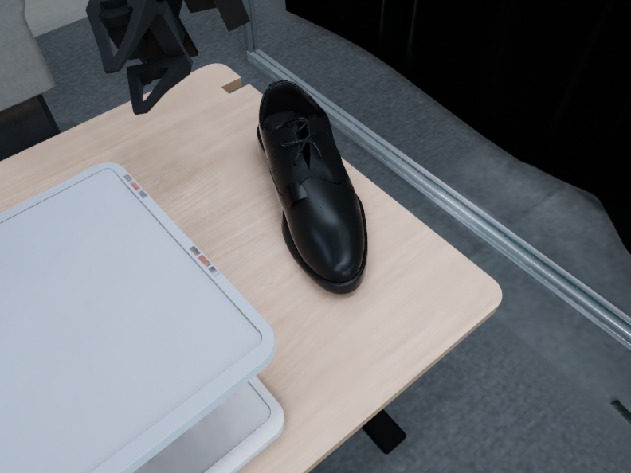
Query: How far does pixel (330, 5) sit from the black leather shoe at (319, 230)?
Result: 1.69m.
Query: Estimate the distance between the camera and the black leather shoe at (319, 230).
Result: 0.60m.
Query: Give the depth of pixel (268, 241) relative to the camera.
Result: 0.66m.
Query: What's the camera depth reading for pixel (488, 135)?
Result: 1.74m.
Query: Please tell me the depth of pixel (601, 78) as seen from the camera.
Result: 1.37m.
